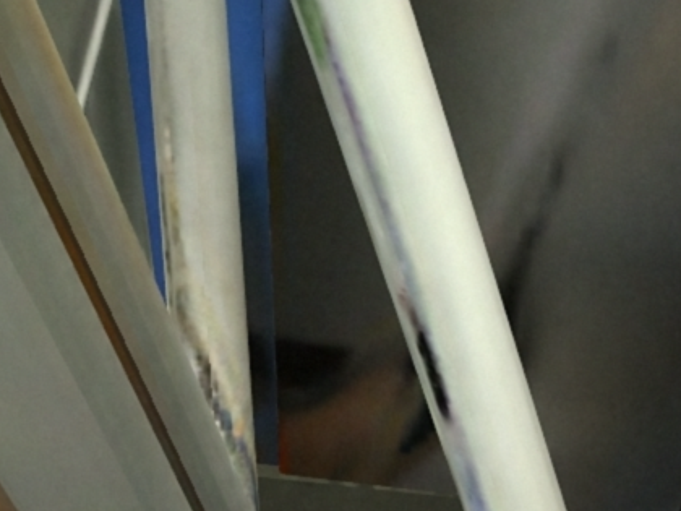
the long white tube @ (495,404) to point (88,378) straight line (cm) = 41.4
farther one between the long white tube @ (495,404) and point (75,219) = long white tube @ (495,404)
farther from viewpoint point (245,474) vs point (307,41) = point (245,474)
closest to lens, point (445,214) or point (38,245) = point (38,245)
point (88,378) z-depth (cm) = 18.0
